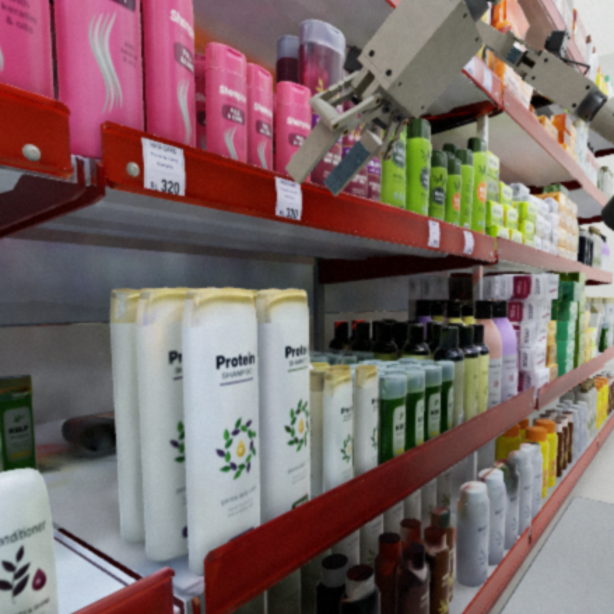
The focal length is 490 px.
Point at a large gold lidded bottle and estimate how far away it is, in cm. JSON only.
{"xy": [220, 495], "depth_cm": 36.2}
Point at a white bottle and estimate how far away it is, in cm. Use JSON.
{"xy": [6, 582], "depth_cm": 26.0}
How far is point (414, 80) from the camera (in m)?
0.405
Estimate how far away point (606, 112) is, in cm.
62.0
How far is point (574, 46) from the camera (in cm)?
147.9
